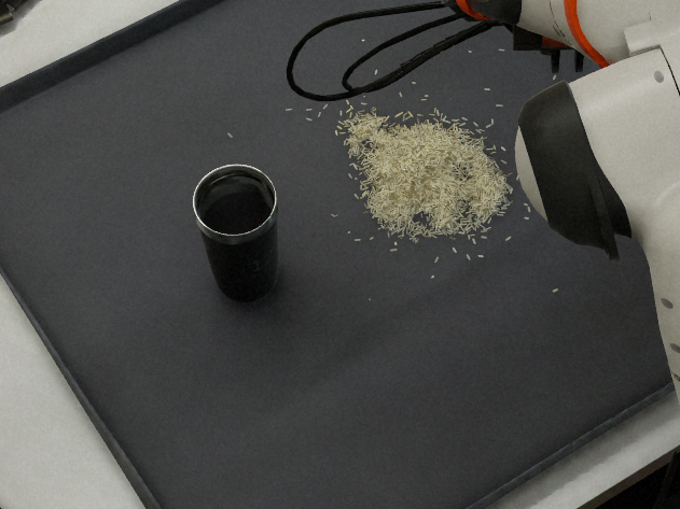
From this vantage point, how far off is the spot at pixel (530, 278) (metres)? -> about 1.87 meters
Tell me how far into the scene the spot at pixel (195, 32) sits, measured from the camera. Answer in metres. -> about 2.02 meters
Quick sanity check: the black tumbler @ (222, 207) more than 4 meters out from the camera? (Y/N) -> N
Distance between the black tumbler @ (222, 207) and the spot at pixel (96, 46) please
Answer in metres. -> about 0.28 meters
